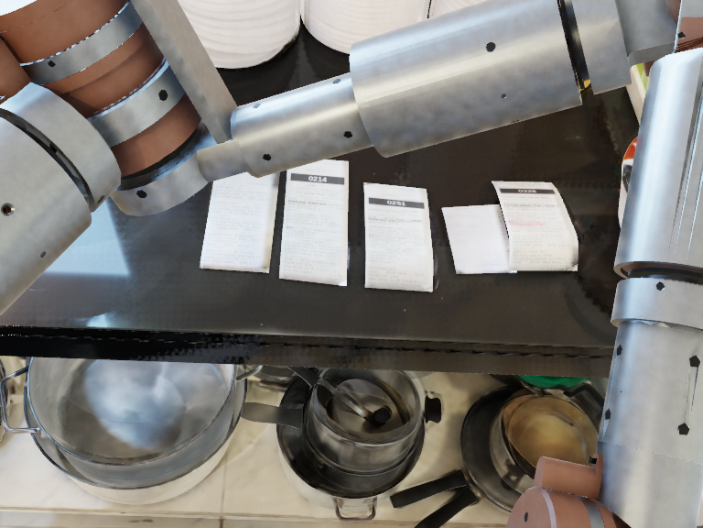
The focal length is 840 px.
Input: Work out how far the long receipt at pixel 318,229 is from the small white note at pixel 489,246. Answer in inches. Round it.
Output: 8 in.
Input: Work out how far pixel 310,451 is from the curled receipt at pixel 531,243. Answer in inches. Round it.
Output: 32 in.
Input: Work out how far pixel 445,19 is from pixel 19,248. Answer in inches. Round it.
Output: 11 in.
Input: Work out how far pixel 471,451 is from pixel 542,399. Answer in inches. Round it.
Output: 7 in.
Input: Work out how far pixel 376,192 is from pixel 100,84. Answer in inches. Round it.
Output: 23 in.
Input: Can you tell if pixel 445,19 is closer to the camera than the small white note at pixel 489,246? True or false?
Output: True.
